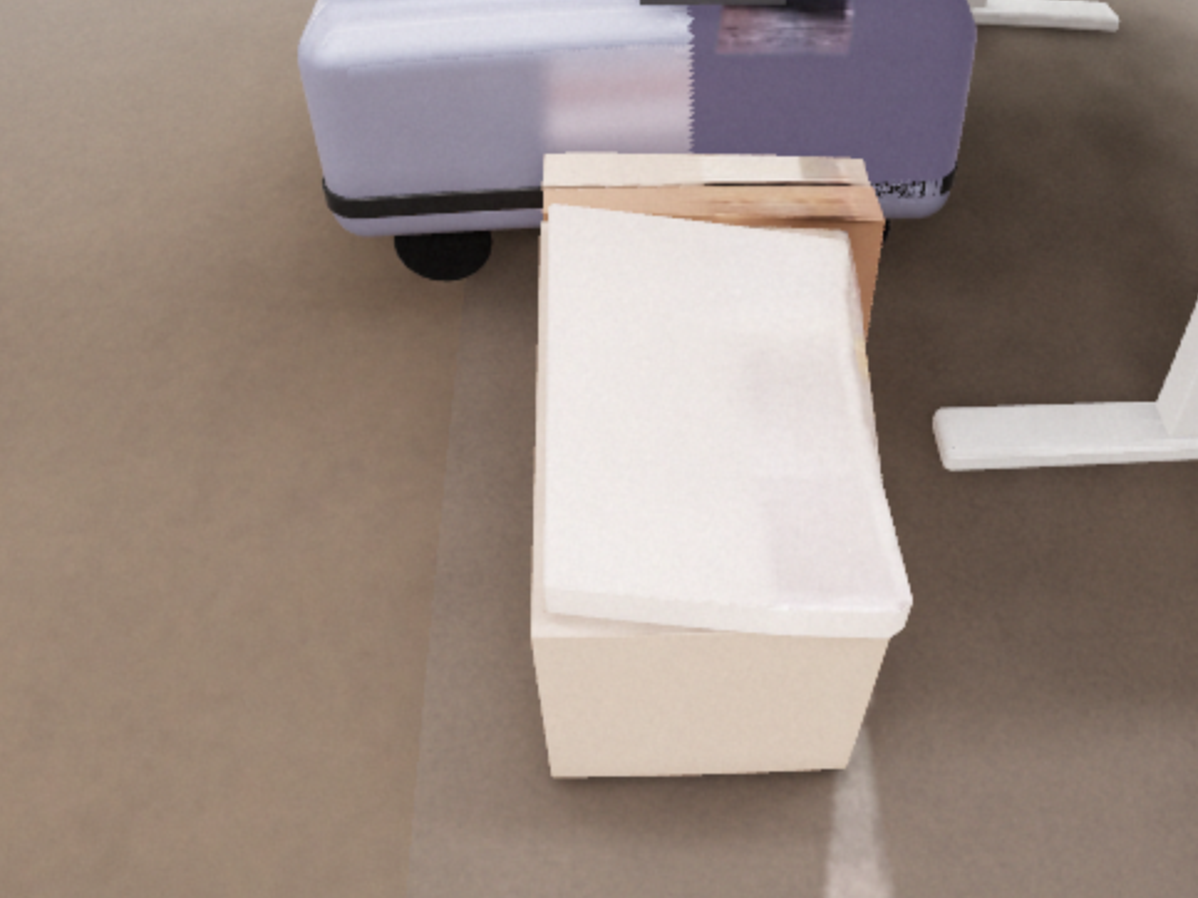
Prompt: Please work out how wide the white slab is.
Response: About 24.3 centimeters across.

